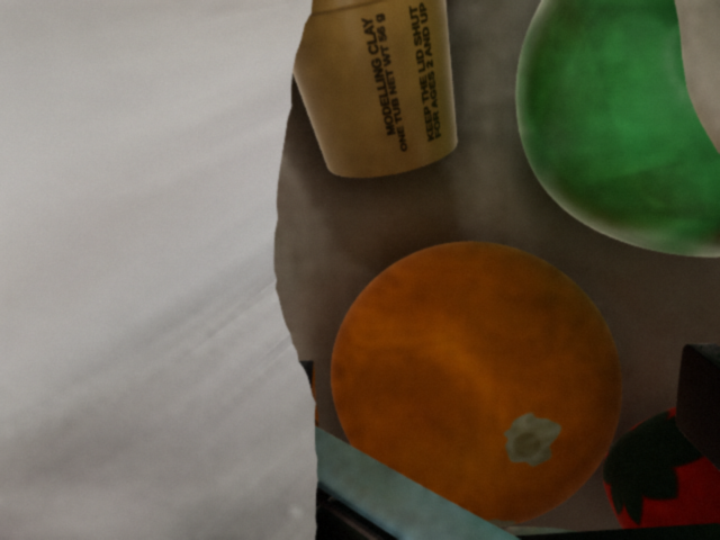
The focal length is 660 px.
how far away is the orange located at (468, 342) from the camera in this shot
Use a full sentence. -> Relative to the camera, the orange located at (468, 342) sits at a depth of 145mm.
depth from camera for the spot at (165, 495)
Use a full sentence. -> The estimated depth of the spot at (165, 495) from the camera is 79mm.
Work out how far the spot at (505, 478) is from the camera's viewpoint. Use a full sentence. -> The camera is separated from the spot at (505, 478) by 148mm.
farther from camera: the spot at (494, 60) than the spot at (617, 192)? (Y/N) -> Y
